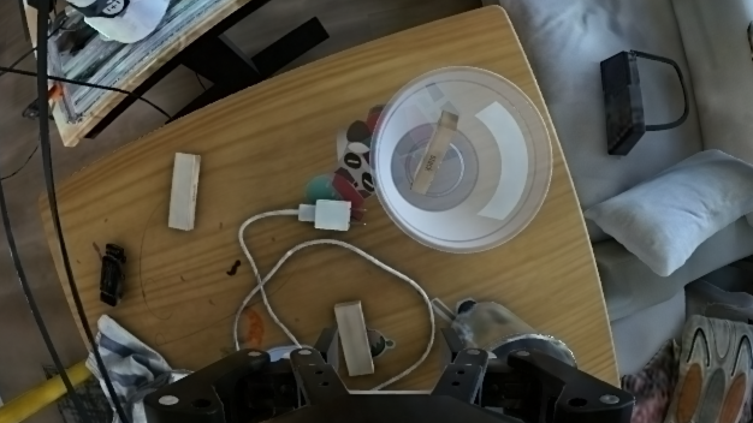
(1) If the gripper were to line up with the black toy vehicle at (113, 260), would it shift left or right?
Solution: The black toy vehicle at (113, 260)? left.
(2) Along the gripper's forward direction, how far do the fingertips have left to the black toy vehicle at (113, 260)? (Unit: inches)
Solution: About 6.5 inches along the axis.
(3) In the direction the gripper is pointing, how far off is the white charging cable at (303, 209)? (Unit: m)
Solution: 0.161 metres from the fingertips.
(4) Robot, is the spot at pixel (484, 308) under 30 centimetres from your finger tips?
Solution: Yes.
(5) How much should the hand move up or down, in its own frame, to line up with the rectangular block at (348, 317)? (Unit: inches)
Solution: Shift 1.3 inches down.
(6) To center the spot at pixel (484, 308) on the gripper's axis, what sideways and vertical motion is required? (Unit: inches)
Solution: You'd move 3.5 inches right and 0.9 inches down.
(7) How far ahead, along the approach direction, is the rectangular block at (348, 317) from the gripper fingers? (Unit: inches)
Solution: 6.9 inches.
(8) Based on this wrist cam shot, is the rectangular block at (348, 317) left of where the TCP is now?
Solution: Yes.
